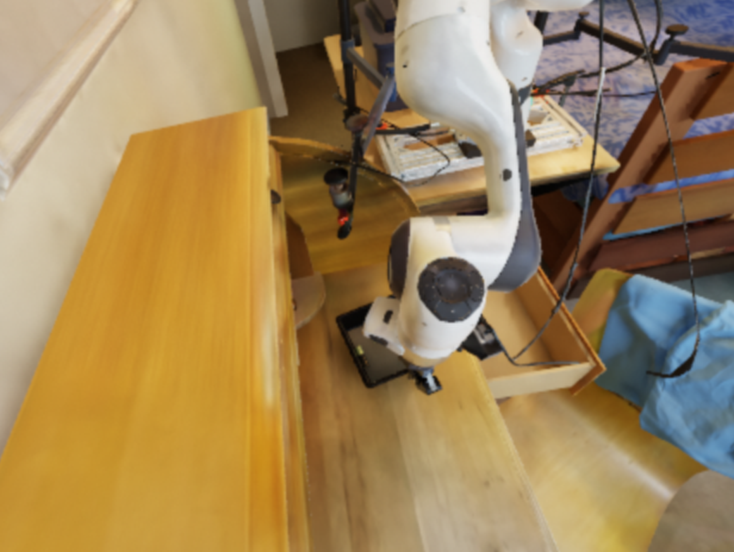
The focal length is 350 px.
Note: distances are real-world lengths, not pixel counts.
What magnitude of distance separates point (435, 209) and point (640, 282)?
459 mm

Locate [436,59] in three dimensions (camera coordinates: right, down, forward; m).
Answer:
(0.068, -0.240, 0.418)

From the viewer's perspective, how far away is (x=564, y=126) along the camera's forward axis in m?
1.04

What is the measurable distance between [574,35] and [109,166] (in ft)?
4.56

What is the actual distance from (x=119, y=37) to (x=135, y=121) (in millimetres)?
168

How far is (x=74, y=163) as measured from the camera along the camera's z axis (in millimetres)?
437

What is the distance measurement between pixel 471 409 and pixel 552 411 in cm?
48.5

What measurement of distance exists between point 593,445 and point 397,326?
798 mm

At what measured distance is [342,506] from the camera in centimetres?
58.3

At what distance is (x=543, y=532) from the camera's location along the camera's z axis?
57.3cm

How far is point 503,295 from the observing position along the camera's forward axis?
41.00 inches

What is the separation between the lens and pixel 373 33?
109.1 cm

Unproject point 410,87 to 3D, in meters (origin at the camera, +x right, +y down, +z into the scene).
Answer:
(0.042, -0.225, 0.443)

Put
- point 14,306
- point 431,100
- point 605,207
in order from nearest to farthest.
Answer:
point 14,306, point 431,100, point 605,207

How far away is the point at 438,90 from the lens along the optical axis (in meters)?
0.43

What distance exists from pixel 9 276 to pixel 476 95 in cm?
54.3

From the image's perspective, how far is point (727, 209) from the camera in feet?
4.66

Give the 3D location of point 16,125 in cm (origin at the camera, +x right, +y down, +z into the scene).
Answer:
(-36.1, -15.4, 30.8)

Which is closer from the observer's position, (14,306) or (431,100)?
(14,306)

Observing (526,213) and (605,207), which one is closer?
(526,213)

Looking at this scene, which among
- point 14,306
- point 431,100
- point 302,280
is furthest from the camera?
point 302,280

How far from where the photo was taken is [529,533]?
57.1 centimetres
